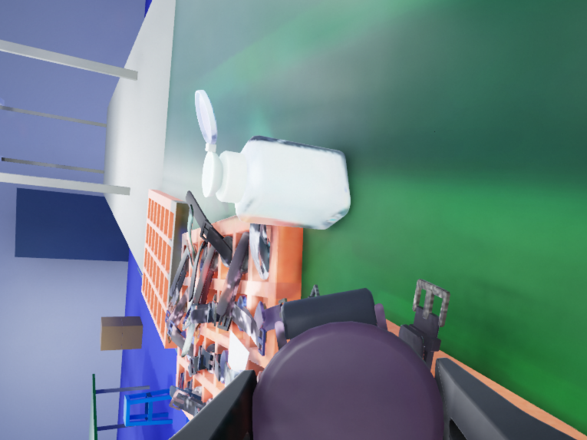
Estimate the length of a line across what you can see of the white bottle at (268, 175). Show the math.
Actual span ≈ 12.6 cm
Opposite edges: (205, 148), (348, 211)
Apparent span = √((348 − 205)² + (211 − 148)²) = 156 px
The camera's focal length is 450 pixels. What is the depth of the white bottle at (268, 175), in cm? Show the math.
Distance = focal length × actual span ÷ apparent span = 450 × 12.6 ÷ 156 = 36.3 cm
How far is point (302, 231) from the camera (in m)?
0.473
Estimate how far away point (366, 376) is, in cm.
10.4
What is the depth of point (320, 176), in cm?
38.0
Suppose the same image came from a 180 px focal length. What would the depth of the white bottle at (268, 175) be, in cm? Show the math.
Distance = focal length × actual span ÷ apparent span = 180 × 12.6 ÷ 156 = 14.5 cm
